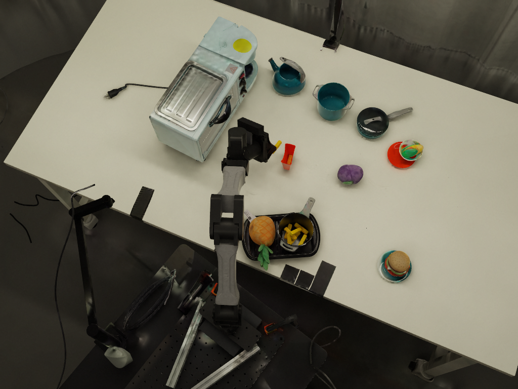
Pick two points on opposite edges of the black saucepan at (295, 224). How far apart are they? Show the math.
True span ≈ 11.1 cm
Edges: (278, 224), (313, 224)
Span in the image = 313 − 278 = 35 px
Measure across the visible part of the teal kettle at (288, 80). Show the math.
True span ≈ 14.3 cm
Edges: (285, 57), (291, 95)
Span in the image = √((291 − 285)² + (95 − 57)²) = 38 px
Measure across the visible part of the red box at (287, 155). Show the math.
True span ≈ 9.0 cm
Edges: (284, 169), (290, 143)
Span in the image = √((290 − 284)² + (169 − 143)²) = 27 px
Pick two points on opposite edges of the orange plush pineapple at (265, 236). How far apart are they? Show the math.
True span ≈ 7.4 cm
Edges: (252, 240), (275, 234)
Span in the image = √((275 − 252)² + (240 − 234)²) = 24 px
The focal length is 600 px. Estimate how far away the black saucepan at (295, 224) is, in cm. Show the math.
Depth = focal length × true span / span in the image = 600 × 11.1 / 35 = 190.3 cm
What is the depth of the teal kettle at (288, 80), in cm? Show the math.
Depth = focal length × true span / span in the image = 600 × 14.3 / 38 = 225.8 cm
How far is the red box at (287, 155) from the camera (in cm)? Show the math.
Depth = focal length × true span / span in the image = 600 × 9.0 / 27 = 200.0 cm
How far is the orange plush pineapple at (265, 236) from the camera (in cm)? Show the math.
Depth = focal length × true span / span in the image = 600 × 7.4 / 24 = 185.0 cm
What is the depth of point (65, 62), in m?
3.231
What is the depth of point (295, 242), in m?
1.992
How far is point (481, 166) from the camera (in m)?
2.078
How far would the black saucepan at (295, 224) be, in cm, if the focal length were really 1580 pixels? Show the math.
Depth = focal length × true span / span in the image = 1580 × 11.1 / 35 = 501.1 cm
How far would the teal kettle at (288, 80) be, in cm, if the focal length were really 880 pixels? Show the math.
Depth = focal length × true span / span in the image = 880 × 14.3 / 38 = 331.2 cm
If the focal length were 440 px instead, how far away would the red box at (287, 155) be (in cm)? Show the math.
Depth = focal length × true span / span in the image = 440 × 9.0 / 27 = 146.7 cm
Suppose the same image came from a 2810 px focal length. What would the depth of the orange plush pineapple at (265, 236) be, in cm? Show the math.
Depth = focal length × true span / span in the image = 2810 × 7.4 / 24 = 866.4 cm
